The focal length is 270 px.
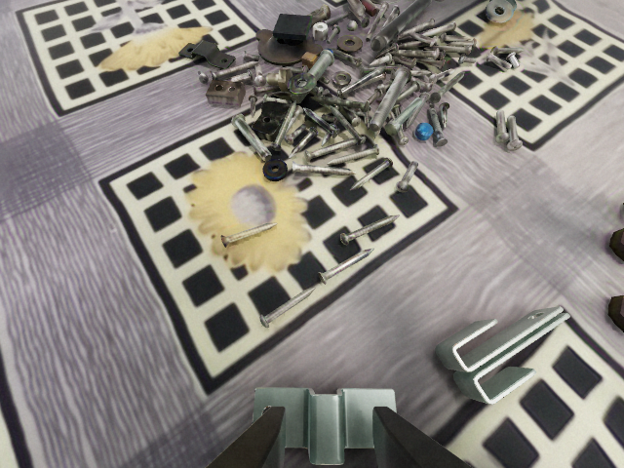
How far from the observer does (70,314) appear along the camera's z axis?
10.5 centimetres

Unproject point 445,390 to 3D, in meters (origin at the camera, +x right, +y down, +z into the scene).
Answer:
(0.048, 0.056, 0.095)

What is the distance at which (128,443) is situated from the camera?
0.089 m

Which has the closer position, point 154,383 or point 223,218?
point 154,383

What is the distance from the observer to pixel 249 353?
0.327 feet

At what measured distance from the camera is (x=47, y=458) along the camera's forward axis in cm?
8.8

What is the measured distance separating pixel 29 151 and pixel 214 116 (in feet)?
0.312

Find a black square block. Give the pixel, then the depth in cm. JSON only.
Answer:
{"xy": [292, 25], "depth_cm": 15.4}

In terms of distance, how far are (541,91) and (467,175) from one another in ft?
0.284

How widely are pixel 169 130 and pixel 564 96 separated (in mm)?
229

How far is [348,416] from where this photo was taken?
0.294 ft

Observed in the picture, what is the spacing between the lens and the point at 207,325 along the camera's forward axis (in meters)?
0.103

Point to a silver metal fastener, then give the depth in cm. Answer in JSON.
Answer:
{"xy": [238, 122], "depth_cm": 13.7}

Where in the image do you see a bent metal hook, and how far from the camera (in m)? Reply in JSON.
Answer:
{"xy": [469, 361], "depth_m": 0.091}

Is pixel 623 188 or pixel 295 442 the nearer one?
pixel 295 442

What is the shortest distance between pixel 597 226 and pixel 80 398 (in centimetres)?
22.3

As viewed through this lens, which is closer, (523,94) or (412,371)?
(412,371)

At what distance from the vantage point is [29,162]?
0.135 m

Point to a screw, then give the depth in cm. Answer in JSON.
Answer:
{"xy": [455, 79], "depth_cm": 15.4}

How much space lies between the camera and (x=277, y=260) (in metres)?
0.114

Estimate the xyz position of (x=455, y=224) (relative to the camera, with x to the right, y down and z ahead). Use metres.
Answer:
(0.065, -0.004, 0.121)
